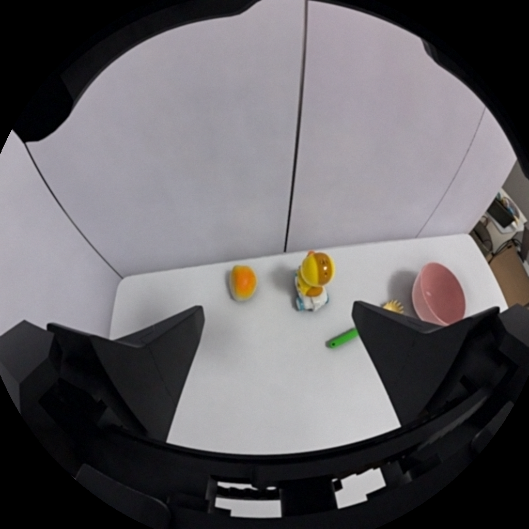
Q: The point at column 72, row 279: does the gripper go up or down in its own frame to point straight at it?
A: down
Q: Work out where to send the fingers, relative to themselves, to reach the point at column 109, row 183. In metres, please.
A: left by 0.238 meters, up by 0.114 meters, forward by 0.142 meters
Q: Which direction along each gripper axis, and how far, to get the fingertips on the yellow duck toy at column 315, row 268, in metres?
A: right by 0.065 meters, down by 0.023 meters, forward by 0.164 meters
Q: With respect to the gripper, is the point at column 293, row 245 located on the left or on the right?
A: right
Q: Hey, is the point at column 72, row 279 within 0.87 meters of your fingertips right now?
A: yes
